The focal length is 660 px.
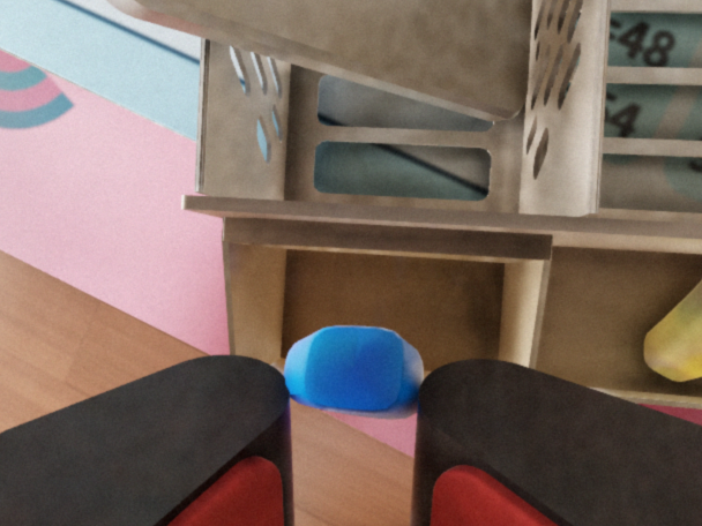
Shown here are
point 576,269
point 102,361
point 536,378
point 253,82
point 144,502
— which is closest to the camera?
point 144,502

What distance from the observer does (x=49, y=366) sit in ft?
3.459

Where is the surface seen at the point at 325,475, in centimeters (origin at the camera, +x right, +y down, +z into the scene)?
(-4.0, 32.8, 100.3)

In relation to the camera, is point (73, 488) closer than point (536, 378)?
Yes

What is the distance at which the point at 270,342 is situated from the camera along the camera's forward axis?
0.220m

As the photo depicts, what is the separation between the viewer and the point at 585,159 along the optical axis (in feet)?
0.459

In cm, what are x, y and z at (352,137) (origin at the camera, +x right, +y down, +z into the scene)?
(0.1, -4.4, 23.3)

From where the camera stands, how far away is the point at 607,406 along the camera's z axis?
0.355ft

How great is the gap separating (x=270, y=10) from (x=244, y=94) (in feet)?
0.121

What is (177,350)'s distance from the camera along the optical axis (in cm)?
103.0

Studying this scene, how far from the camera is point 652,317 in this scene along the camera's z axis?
0.725 feet

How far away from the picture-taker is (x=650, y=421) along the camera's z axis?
0.105 meters

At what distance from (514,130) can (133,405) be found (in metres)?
0.166

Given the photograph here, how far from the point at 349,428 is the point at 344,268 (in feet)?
2.640

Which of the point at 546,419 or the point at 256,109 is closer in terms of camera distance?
the point at 546,419

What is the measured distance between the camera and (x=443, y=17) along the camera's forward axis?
0.185 m

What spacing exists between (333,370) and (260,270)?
0.342 feet
